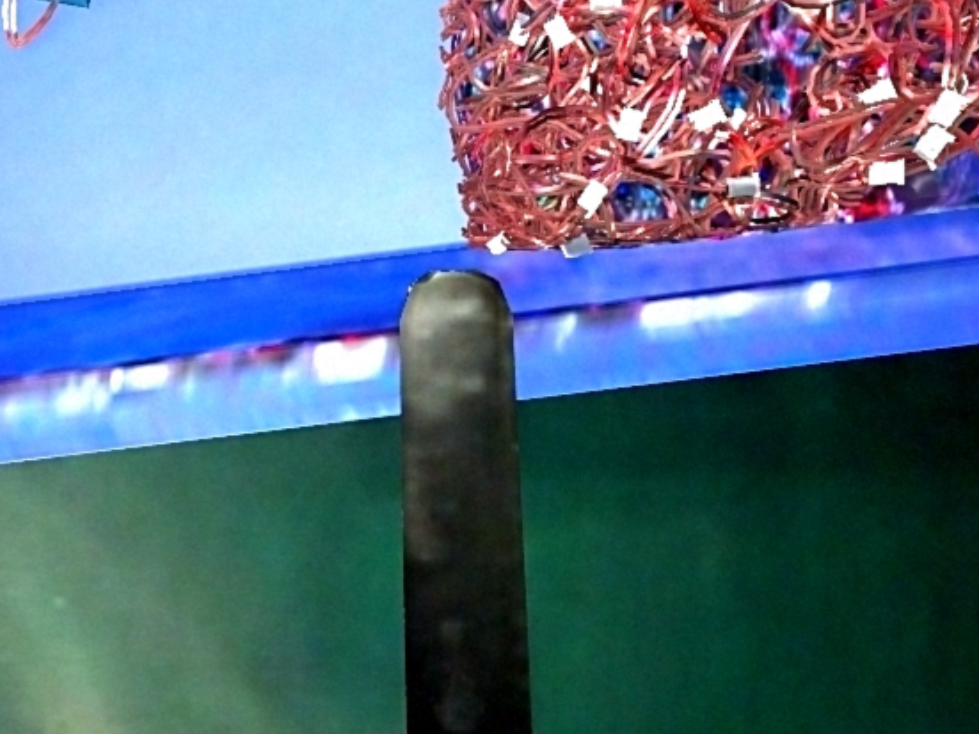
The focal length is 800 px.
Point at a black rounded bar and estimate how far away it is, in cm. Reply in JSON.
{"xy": [468, 660], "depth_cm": 7.5}
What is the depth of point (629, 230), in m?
0.13
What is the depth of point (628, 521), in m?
0.18
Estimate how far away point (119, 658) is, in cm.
18.0
